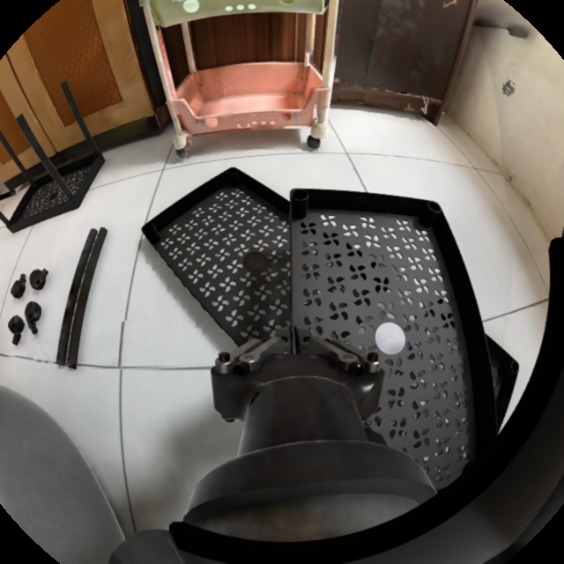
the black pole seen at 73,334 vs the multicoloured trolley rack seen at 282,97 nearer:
the black pole
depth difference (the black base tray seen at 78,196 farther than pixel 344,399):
38 cm
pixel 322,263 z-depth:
28 cm
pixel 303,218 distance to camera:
32 cm
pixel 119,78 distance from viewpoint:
39 cm
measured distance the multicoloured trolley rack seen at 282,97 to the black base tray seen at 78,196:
61 cm
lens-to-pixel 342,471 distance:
4 cm
